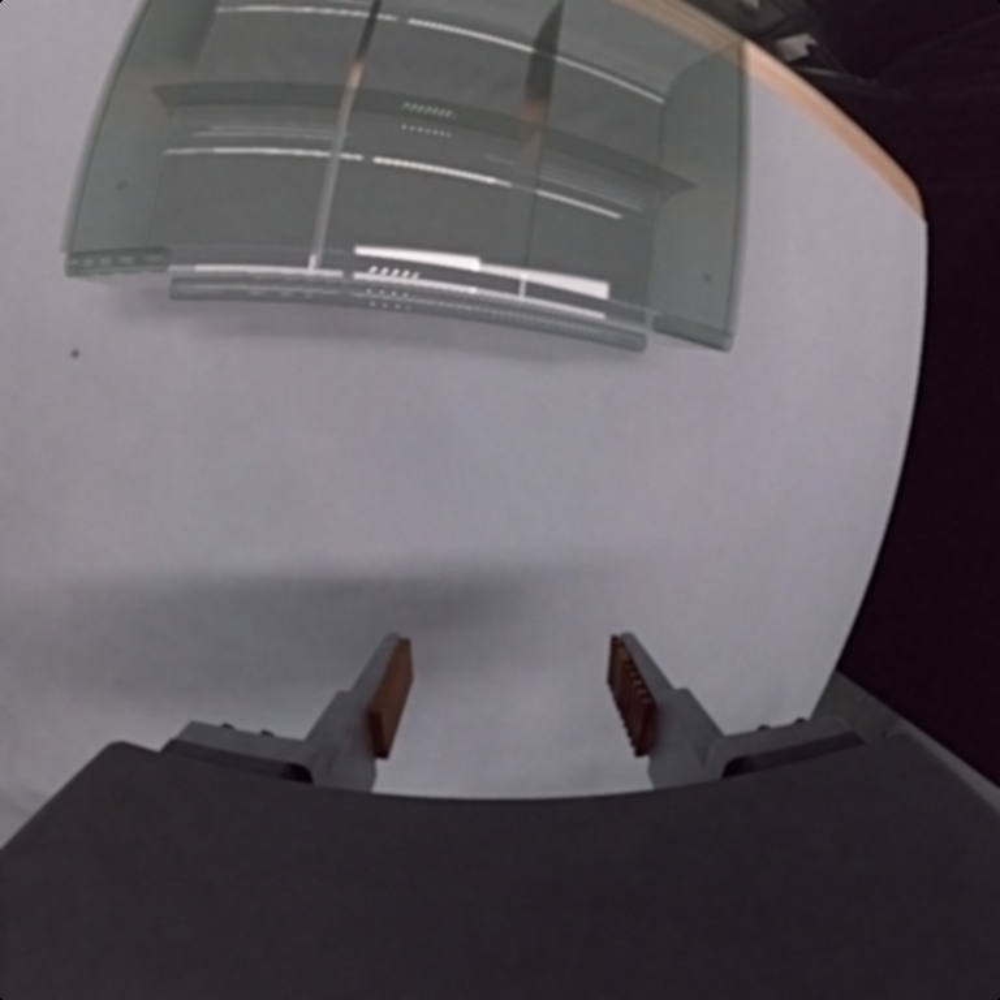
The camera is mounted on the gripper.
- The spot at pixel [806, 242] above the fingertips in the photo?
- yes
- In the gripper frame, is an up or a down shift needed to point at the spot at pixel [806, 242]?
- up
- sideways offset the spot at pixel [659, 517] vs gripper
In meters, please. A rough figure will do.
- right: 0.07 meters
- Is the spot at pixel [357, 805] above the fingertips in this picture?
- no
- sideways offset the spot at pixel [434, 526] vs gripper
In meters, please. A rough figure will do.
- left: 0.03 meters
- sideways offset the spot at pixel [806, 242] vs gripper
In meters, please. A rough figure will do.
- right: 0.15 meters
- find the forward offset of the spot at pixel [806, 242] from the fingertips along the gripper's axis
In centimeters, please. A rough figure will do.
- 8 centimeters
